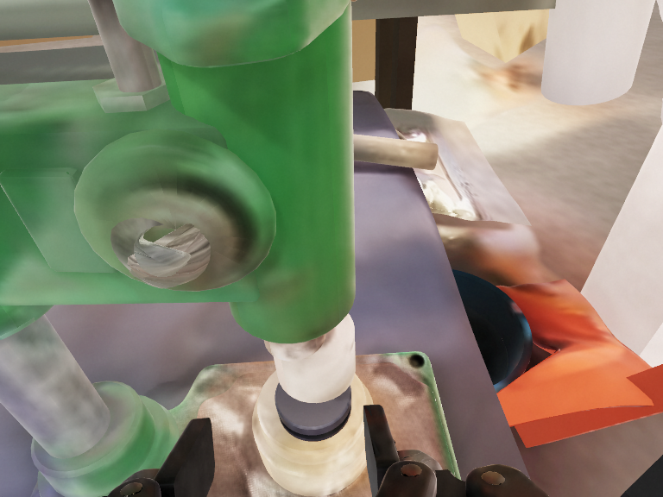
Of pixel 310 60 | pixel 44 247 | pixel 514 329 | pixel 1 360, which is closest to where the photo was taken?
pixel 310 60

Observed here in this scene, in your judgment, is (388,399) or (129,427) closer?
(129,427)

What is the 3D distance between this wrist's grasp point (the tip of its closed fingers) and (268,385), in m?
0.058

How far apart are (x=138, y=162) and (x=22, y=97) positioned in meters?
0.048

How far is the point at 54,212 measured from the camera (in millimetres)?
104

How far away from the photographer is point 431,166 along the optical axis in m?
0.451

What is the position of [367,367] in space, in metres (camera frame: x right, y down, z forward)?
(0.021, 0.070, 0.261)

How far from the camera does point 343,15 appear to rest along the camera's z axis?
92mm

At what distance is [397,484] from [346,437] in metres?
0.092

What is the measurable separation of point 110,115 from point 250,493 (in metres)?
0.183

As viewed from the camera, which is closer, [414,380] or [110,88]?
[110,88]

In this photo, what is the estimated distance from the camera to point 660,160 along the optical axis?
651mm

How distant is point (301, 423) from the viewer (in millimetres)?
184

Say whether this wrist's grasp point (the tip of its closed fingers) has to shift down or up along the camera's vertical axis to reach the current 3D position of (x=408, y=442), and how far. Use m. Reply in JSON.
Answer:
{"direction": "down", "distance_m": 0.033}

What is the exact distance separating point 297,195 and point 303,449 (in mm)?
127

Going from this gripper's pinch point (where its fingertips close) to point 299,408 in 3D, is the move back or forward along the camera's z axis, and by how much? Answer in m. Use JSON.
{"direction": "forward", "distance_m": 0.033}

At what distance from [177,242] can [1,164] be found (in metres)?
0.043

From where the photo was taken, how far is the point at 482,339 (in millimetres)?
757

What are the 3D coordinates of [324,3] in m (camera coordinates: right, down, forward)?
(-0.001, -0.043, 0.078)

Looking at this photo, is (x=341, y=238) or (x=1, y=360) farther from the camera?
(x=1, y=360)

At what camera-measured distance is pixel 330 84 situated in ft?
0.314

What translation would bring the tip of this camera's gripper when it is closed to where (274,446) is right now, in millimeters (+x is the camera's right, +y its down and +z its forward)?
(-10, 21, 37)

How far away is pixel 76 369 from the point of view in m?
0.183

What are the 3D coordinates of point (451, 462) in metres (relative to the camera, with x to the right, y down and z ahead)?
(0.059, 0.105, 0.216)

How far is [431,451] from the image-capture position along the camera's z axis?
0.221 metres

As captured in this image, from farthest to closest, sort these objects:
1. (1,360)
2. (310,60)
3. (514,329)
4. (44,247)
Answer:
1. (514,329)
2. (1,360)
3. (44,247)
4. (310,60)
